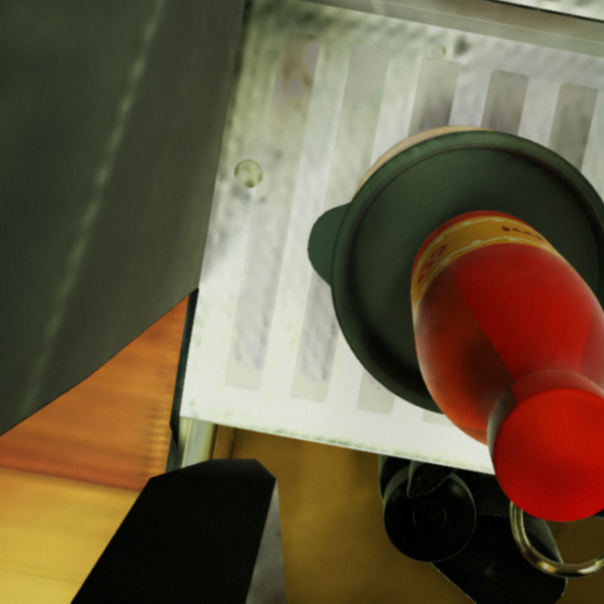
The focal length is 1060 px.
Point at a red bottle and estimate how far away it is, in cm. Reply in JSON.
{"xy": [501, 352], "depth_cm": 14.7}
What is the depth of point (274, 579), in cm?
12.1
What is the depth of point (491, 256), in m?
0.170
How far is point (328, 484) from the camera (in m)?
0.393
